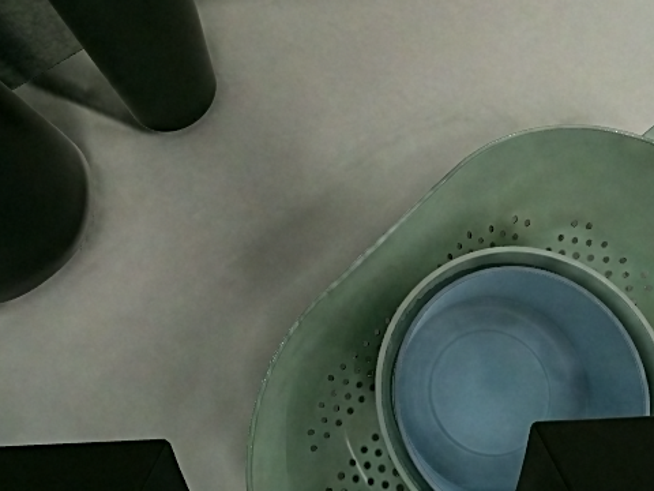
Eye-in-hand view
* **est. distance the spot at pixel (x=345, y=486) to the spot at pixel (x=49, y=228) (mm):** 213
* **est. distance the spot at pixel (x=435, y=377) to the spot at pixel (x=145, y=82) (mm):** 231
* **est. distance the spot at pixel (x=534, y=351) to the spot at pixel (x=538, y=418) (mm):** 35
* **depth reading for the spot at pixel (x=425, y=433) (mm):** 272
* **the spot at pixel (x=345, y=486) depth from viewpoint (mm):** 283
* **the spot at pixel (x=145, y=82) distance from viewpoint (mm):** 309
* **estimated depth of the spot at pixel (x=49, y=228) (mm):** 300
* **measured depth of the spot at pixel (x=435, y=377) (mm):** 278
